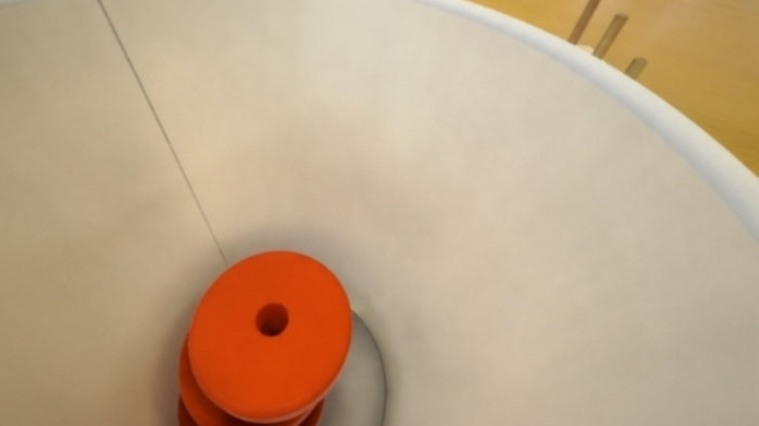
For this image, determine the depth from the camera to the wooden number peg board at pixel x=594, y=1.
22.5 cm
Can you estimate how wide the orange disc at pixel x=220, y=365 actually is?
3.6 cm
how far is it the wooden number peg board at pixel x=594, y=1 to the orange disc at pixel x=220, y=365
30.8 cm
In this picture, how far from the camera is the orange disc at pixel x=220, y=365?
6.7 cm
